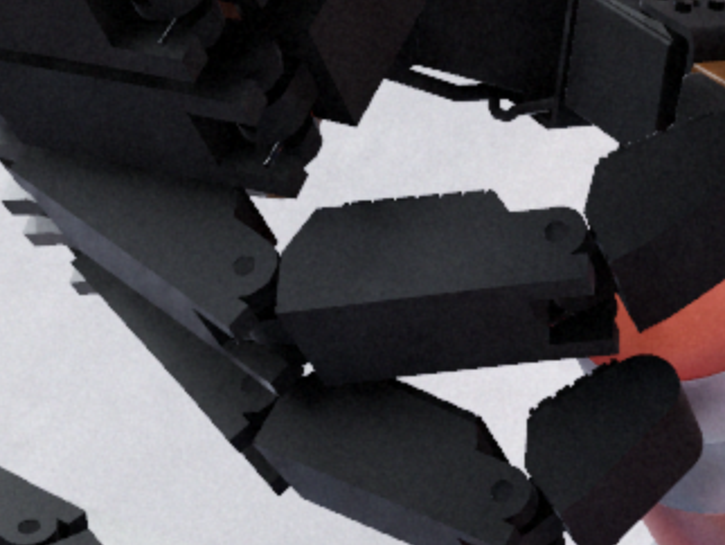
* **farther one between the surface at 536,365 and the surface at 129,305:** The surface at 536,365.
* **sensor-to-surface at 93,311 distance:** 2079 mm.
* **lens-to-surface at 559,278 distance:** 302 mm.
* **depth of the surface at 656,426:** 320 mm.
